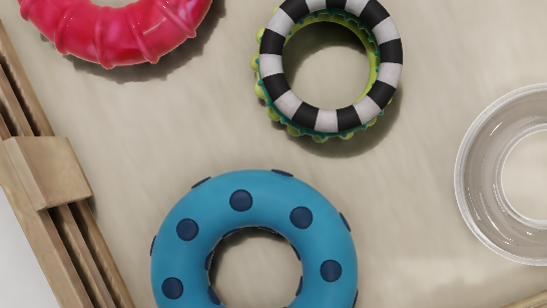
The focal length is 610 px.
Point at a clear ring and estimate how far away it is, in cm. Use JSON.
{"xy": [485, 198], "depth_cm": 27.3}
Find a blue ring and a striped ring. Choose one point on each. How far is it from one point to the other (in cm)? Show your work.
Blue ring: at (316, 305), depth ≈ 27.4 cm
Striped ring: at (288, 9), depth ≈ 24.8 cm
Difference across the image ≈ 12.5 cm
Depth difference = 27.4 − 24.8 = 2.6 cm
Distance = √(difference across the image² + depth difference²) = √(12.5² + 2.6²) = 12.8 cm
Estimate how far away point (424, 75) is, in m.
0.285
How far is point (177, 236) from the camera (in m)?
0.269
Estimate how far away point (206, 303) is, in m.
0.279
